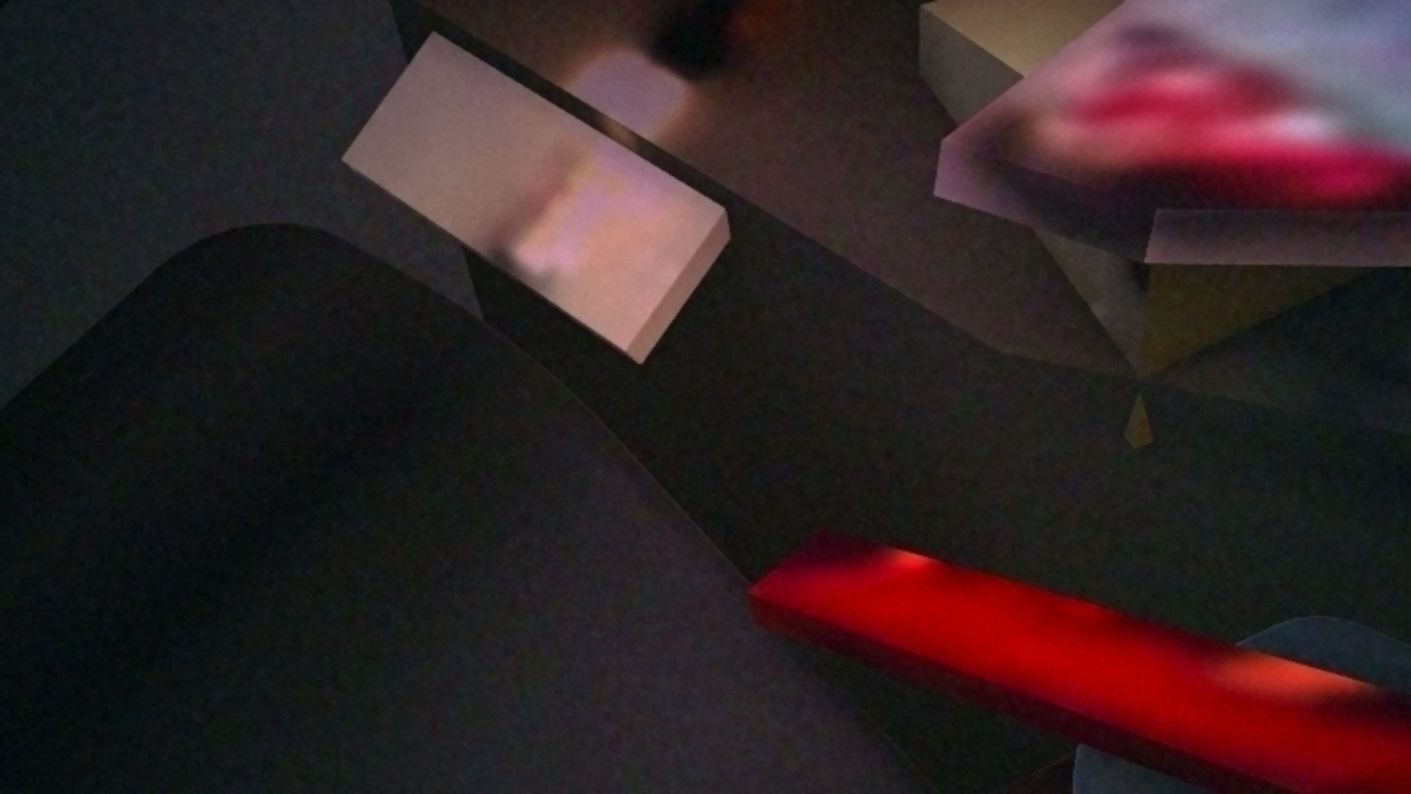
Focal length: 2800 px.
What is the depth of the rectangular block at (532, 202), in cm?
91.1
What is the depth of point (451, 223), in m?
0.91
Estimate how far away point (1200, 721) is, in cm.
66.5
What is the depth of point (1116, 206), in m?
0.72
